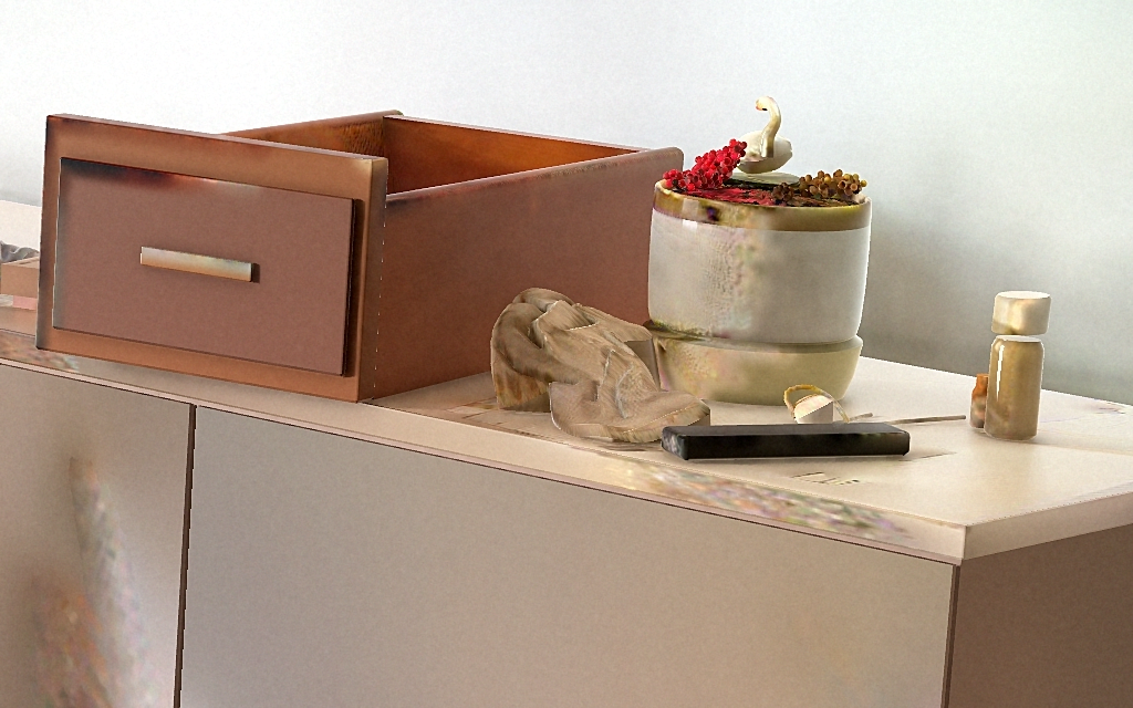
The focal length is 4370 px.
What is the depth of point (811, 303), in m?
2.751
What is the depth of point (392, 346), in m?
2.701
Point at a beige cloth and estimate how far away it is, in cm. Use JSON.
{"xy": [565, 357], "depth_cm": 269.5}
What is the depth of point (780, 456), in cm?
259.0
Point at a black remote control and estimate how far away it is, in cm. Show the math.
Pixel: (835, 435)
Edge pixels: (660, 443), (910, 439)
Size in pixels = √((910 - 660)² + (443 - 439)²) = 250 px
Physical size ≈ 15.6 cm
Distance = focal length × physical size / size in pixels = 4370 × 15.6 / 250 = 272.7 cm
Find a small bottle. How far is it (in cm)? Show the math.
Pixel: (1006, 355)
Edge pixels: (988, 385), (1040, 390)
Size in pixels = √((1040 - 988)² + (390 - 385)²) = 52 px
Physical size ≈ 3.3 cm
Distance = focal length × physical size / size in pixels = 4370 × 3.3 / 52 = 277.3 cm
